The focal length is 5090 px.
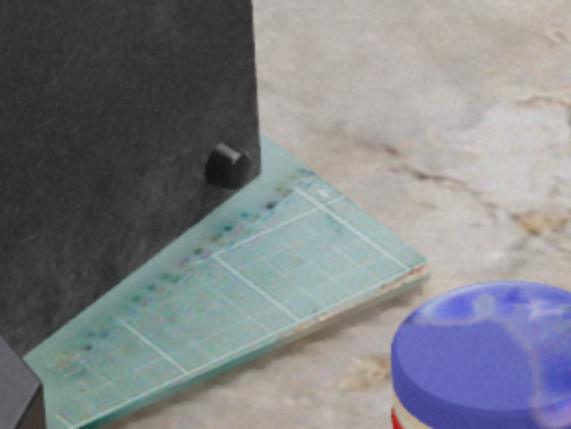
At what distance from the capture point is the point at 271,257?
311.0 cm

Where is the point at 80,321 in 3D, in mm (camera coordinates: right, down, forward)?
(-124, 64, 3064)

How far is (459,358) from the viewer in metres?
2.75

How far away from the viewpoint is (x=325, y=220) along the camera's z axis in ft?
10.30

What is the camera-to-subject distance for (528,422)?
2711 mm

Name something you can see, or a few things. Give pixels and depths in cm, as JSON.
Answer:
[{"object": "green cutting mat", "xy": [220, 319], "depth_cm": 305.9}]

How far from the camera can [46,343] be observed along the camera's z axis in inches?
119.97

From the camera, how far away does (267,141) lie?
3.22 metres

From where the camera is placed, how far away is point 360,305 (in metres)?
3.07

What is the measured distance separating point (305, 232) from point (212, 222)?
59 mm

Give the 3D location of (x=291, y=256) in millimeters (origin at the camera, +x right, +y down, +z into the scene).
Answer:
(4, 25, 3111)

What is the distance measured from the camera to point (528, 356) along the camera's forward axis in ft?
9.02
